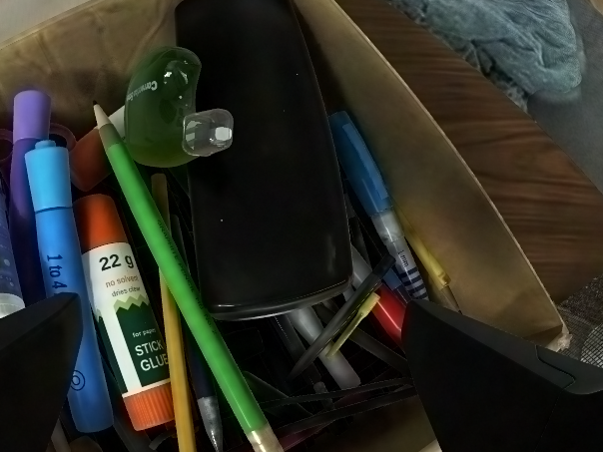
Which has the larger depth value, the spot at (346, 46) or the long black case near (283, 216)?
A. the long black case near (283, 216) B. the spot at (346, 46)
B
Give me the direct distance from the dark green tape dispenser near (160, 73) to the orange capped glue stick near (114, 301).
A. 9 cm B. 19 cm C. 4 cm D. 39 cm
A
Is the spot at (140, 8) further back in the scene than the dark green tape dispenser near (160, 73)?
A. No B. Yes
B
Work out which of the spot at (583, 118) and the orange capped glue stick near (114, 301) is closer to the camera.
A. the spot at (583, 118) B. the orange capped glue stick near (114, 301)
B
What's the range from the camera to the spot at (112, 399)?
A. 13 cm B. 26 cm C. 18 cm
C
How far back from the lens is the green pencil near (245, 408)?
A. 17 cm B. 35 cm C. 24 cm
A
